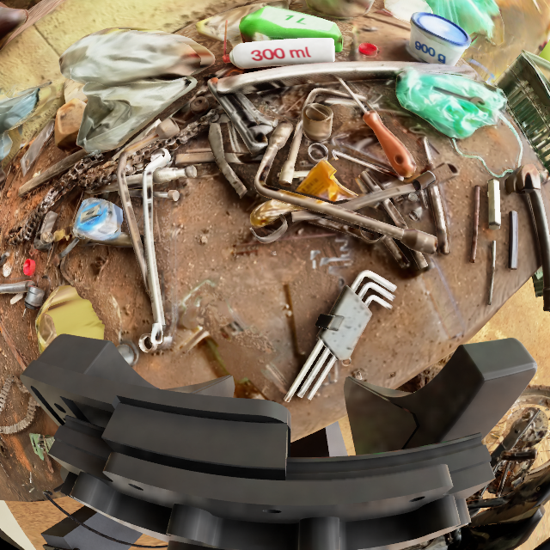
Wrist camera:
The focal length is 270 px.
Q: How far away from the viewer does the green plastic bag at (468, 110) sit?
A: I'd estimate 29.2cm.
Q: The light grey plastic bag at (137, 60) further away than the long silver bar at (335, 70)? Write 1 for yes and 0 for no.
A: 0
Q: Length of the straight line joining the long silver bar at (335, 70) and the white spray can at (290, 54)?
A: ~7.6cm
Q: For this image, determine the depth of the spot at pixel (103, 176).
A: Somewhere near 32.8cm.
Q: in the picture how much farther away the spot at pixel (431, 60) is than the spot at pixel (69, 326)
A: 7.4cm.
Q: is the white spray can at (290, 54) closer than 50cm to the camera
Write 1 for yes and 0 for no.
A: 1
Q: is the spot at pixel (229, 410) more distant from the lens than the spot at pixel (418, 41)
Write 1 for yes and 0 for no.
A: 0
